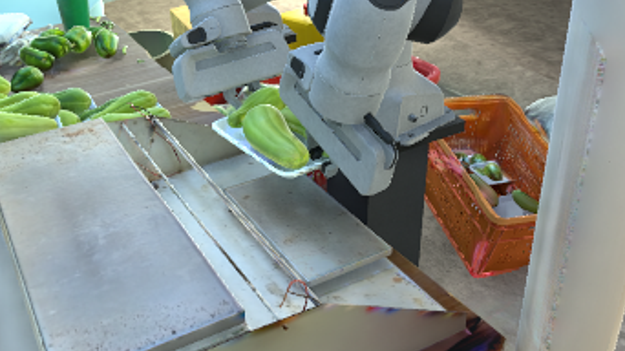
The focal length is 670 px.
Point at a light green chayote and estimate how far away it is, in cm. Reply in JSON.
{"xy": [256, 125], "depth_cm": 94.0}
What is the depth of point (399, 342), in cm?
78.7
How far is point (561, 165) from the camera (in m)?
0.67
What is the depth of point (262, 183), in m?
1.11
